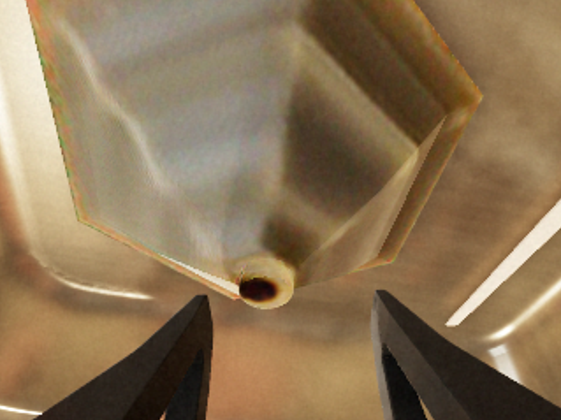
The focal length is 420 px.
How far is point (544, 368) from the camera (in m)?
0.240
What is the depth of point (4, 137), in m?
0.154
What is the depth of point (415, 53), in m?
0.127
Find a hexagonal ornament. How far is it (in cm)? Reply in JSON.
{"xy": [238, 21], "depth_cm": 10.9}
